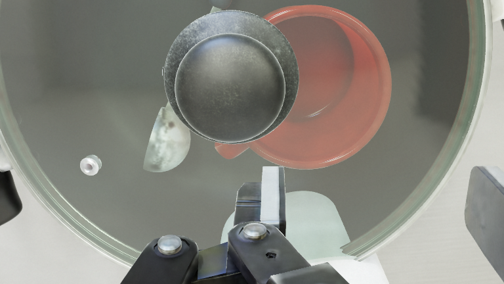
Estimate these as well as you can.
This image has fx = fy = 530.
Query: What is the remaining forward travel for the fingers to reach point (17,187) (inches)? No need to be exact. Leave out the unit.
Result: 8
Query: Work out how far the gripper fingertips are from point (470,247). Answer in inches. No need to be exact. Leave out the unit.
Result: 11
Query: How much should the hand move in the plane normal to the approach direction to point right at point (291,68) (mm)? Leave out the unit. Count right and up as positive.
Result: [-23, 18]
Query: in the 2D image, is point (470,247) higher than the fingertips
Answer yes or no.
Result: No.
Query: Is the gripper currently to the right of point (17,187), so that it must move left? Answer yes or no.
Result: Yes.
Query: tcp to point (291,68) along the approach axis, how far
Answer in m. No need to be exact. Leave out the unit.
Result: 0.08
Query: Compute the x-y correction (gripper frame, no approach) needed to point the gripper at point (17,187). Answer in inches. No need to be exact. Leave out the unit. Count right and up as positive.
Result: [-9, -4]
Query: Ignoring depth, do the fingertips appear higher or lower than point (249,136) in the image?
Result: Lower.
